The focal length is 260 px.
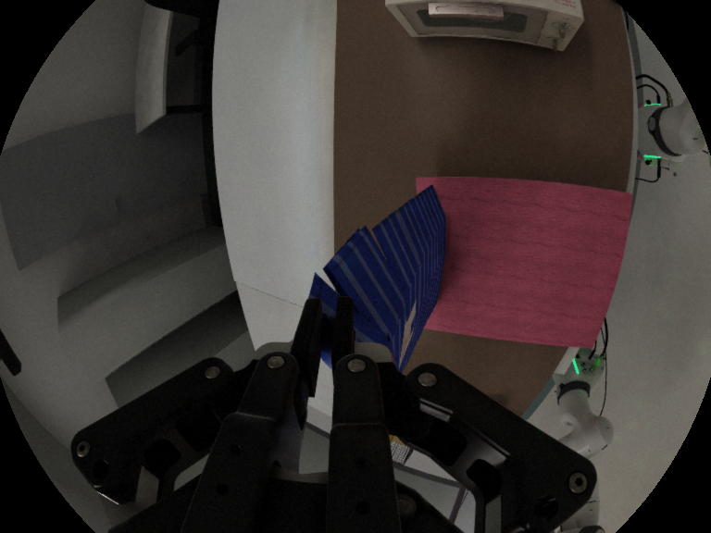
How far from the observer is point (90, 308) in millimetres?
995

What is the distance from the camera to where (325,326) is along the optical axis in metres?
0.102

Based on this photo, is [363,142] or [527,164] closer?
[527,164]

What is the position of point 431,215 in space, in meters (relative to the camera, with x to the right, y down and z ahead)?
(0.133, -0.089, 0.426)

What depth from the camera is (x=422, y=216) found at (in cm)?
38.2

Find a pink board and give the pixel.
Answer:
(554, 254)

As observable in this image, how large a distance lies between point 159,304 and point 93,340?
58.2cm

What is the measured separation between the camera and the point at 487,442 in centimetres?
4.2

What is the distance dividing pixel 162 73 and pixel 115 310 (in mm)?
1547

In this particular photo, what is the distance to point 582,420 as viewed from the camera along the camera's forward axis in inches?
16.59

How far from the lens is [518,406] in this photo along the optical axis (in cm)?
71.3

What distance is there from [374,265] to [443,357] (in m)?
0.706

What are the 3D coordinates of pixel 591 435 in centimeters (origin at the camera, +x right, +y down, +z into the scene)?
(61.4, 44.0, 35.7)

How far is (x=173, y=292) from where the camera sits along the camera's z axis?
1.547 meters

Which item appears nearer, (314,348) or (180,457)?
(180,457)

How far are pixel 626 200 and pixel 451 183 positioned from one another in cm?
39.3

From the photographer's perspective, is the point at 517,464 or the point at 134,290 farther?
the point at 134,290

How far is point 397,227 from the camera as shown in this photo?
29.1cm
